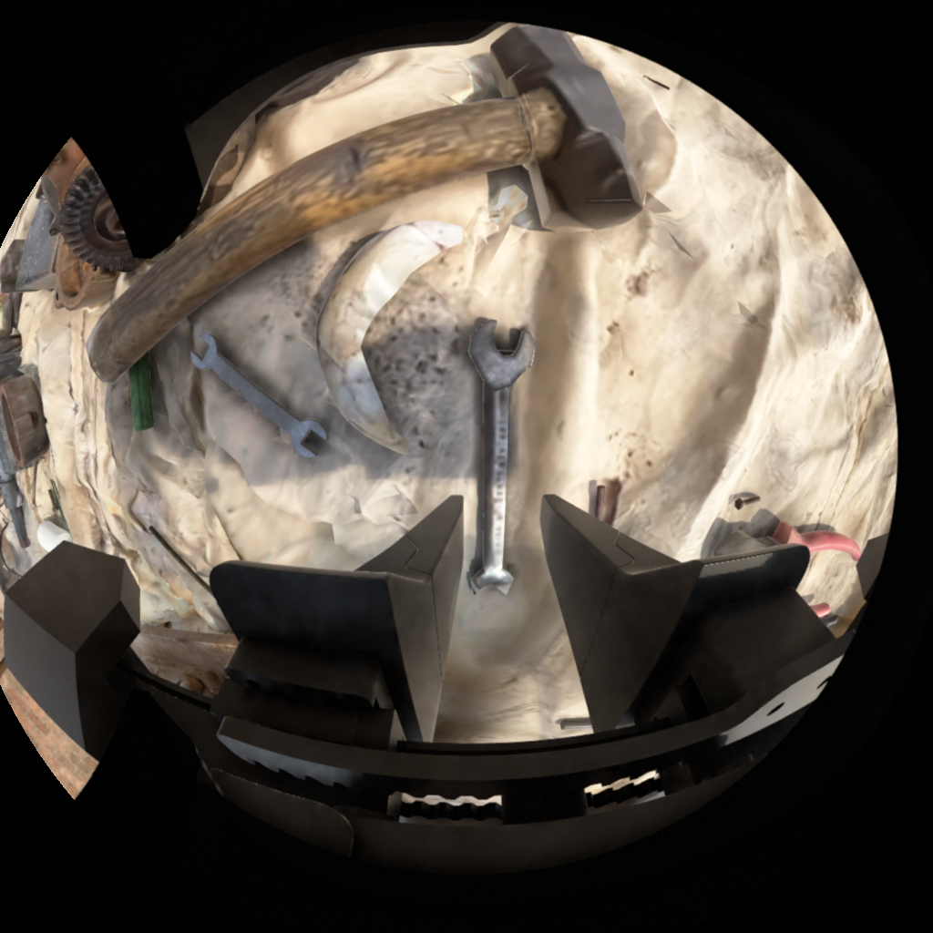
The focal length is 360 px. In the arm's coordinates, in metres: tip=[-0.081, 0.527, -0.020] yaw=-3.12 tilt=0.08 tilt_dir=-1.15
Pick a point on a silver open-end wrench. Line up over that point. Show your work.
Silver open-end wrench: pixel (494, 398)
Where the gripper would land: (497, 471)
Offset right in the picture ≈ -0.002 m
Offset up in the picture ≈ 0.031 m
Picture right, in the arm's axes = (cos(yaw), sin(yaw)) = (cos(-3.12), sin(-3.12)) = (-1.000, -0.022)
Picture up, in the arm's axes = (-sin(yaw), cos(yaw)) = (0.022, -1.000)
Move = offset right × picture right + offset up × picture up = -0.002 × (-1.000, -0.022) + 0.031 × (0.022, -1.000) = (0.003, -0.031) m
New position = tip + move = (-0.081, 0.527) + (0.003, -0.031) = (-0.078, 0.496) m
Length of the move = √(0.003² + (-0.031)²) = 0.031 m
Lined up before moving (within 0.02 m)? 0.031 ≥ 0.02, so no
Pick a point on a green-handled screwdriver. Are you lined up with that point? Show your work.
Green-handled screwdriver: pixel (140, 397)
Where the gripper would land: (497, 471)
Offset right in the picture ≈ -0.202 m
Offset up in the picture ≈ 0.044 m
Picture right, in the arm's axes = (cos(yaw), sin(yaw)) = (cos(-3.12), sin(-3.12)) = (-1.000, -0.022)
Picture up, in the arm's axes = (-sin(yaw), cos(yaw)) = (0.022, -1.000)
Move = offset right × picture right + offset up × picture up = -0.202 × (-1.000, -0.022) + 0.044 × (0.022, -1.000) = (0.203, -0.040) m
New position = tip + move = (-0.081, 0.527) + (0.203, -0.040) = (0.122, 0.487) m
Length of the move = √(0.203² + (-0.040)²) = 0.207 m
Lined up (within 0.02 m)? 0.207 ≥ 0.02, so no
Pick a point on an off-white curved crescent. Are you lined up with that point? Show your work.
Off-white curved crescent: pixel (352, 377)
Where the gripper would land: (497, 471)
Offset right in the picture ≈ -0.052 m
Offset up in the picture ≈ 0.042 m
Picture right, in the arm's axes = (cos(yaw), sin(yaw)) = (cos(-3.12), sin(-3.12)) = (-1.000, -0.022)
Picture up, in the arm's axes = (-sin(yaw), cos(yaw)) = (0.022, -1.000)
Move = offset right × picture right + offset up × picture up = -0.052 × (-1.000, -0.022) + 0.042 × (0.022, -1.000) = (0.053, -0.041) m
New position = tip + move = (-0.081, 0.527) + (0.053, -0.041) = (-0.028, 0.486) m
Length of the move = √(0.053² + (-0.041)²) = 0.067 m
Lined up (within 0.02 m)? 0.067 ≥ 0.02, so no
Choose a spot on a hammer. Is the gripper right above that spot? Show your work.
Hammer: pixel (584, 188)
Where the gripper would land: (497, 471)
Offset right in the picture ≈ 0.027 m
Offset up in the picture ≈ 0.109 m
Picture right, in the arm's axes = (cos(yaw), sin(yaw)) = (cos(-3.12), sin(-3.12)) = (-1.000, -0.022)
Picture up, in the arm's axes = (-sin(yaw), cos(yaw)) = (0.022, -1.000)
Move = offset right × picture right + offset up × picture up = 0.027 × (-1.000, -0.022) + 0.109 × (0.022, -1.000) = (-0.025, -0.110) m
New position = tip + move = (-0.081, 0.527) + (-0.025, -0.110) = (-0.106, 0.417) m
Length of the move = √((-0.025)² + (-0.110)²) = 0.113 m
Lined up (within 0.02 m)? 0.113 ≥ 0.02, so no
